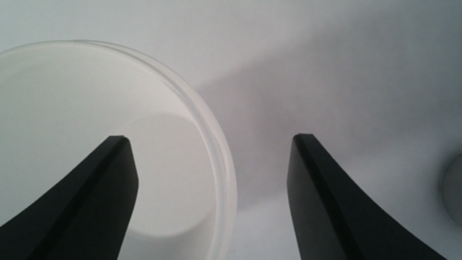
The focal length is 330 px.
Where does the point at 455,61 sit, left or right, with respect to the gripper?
right

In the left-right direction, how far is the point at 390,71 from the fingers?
0.121 m to the right

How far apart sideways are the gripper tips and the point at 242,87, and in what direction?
0.014 m to the right

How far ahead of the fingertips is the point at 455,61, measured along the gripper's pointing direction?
0.144 m

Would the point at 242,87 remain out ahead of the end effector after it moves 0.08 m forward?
yes

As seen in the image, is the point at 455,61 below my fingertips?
no

